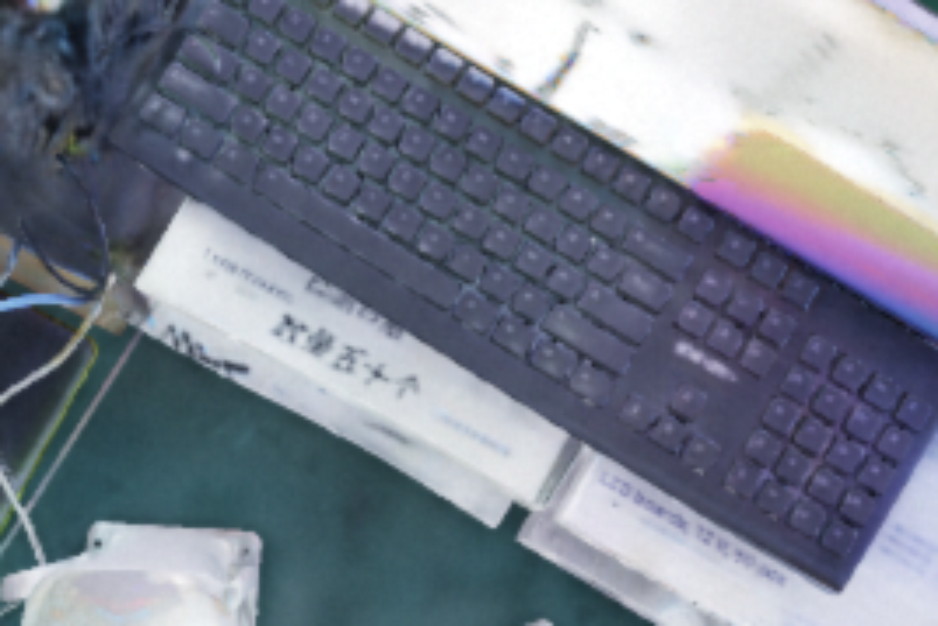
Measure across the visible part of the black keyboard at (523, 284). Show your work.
Real size: about 13.8 cm
Edges: (469, 372), (610, 147)
Apparent size = sqrt((610 - 469)^2 + (372 - 147)^2) = 266 px
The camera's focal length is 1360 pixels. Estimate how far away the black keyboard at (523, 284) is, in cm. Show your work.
Depth = focal length * real size / apparent size = 1360 * 13.8 / 266 = 70.6 cm
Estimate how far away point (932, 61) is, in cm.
44.1
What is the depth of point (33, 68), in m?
0.679
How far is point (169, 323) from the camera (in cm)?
77.5
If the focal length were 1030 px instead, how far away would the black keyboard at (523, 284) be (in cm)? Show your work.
Depth = focal length * real size / apparent size = 1030 * 13.8 / 266 = 53.4 cm
